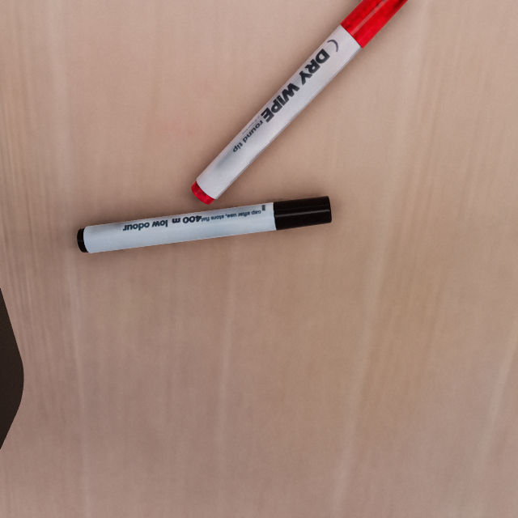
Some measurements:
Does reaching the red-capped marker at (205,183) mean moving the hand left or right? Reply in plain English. With the gripper as reference, the red-capped marker at (205,183) sits to the left.
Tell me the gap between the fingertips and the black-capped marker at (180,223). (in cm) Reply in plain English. From the fingertips, the distance to the black-capped marker at (180,223) comes to 25.8 cm.
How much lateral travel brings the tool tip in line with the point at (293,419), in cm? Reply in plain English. The horizontal offset in the image from the tool tip to the point at (293,419) is 1.9 cm right.
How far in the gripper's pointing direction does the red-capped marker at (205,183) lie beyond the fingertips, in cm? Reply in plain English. Along where the gripper points, the separation between its tips and the red-capped marker at (205,183) is 22.8 cm.
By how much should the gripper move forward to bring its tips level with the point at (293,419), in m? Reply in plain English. Depth-wise, along the approach, the point at (293,419) lies in front of the fingers by 0.215 m.
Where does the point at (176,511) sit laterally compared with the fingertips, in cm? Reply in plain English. Compared with the fingertips, the point at (176,511) sits off to the side by 6.6 cm left.
